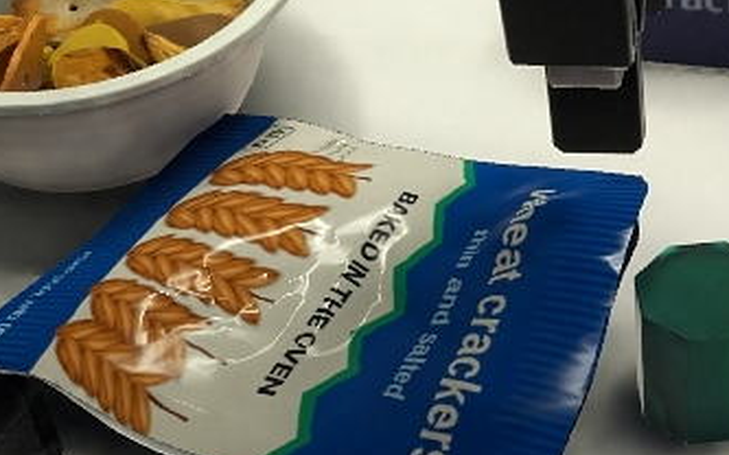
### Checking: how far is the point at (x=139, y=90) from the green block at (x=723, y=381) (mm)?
193

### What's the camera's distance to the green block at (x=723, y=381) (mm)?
578

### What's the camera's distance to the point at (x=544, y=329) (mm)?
572

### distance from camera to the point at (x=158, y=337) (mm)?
610

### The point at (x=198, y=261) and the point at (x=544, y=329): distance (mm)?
111

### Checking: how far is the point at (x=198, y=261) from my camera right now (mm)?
627

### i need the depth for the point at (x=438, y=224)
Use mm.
625

